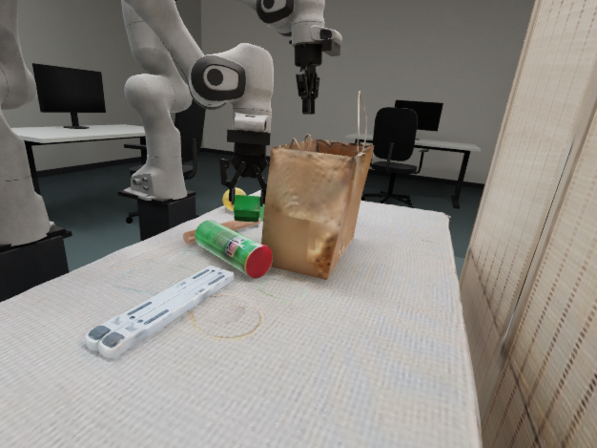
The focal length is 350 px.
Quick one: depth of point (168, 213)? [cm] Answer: 117.5 centimeters
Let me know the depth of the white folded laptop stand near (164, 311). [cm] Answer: 54.9 centimeters
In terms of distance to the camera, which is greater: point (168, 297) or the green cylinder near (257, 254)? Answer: The green cylinder near (257, 254)
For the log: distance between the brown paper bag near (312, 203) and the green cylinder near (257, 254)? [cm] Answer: 14.9 centimeters
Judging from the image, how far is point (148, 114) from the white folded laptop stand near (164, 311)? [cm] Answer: 75.4 centimeters
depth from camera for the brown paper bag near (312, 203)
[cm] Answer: 68.7 centimeters
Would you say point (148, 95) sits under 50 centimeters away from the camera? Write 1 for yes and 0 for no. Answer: 0
